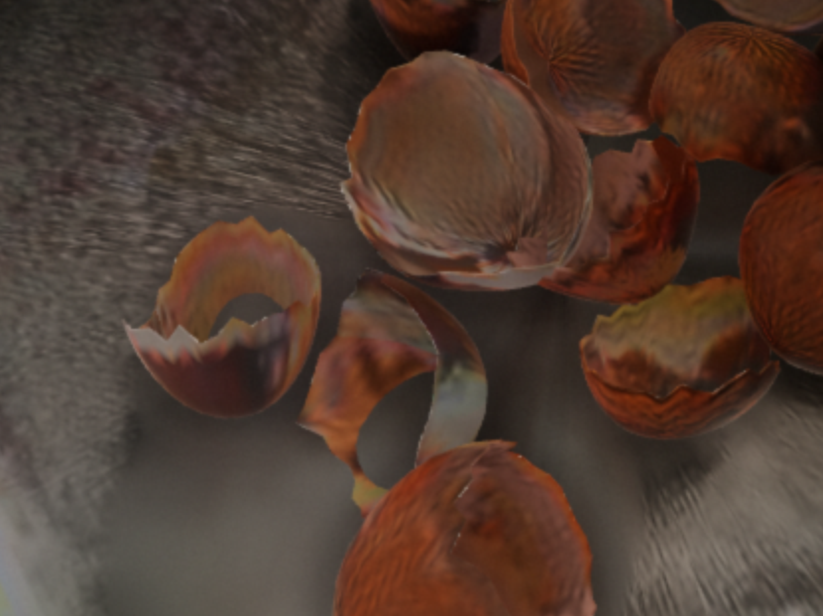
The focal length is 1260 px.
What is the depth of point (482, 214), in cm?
28.5
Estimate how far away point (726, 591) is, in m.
0.243
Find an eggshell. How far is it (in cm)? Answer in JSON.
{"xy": [250, 359], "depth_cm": 25.7}
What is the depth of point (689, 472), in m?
0.254
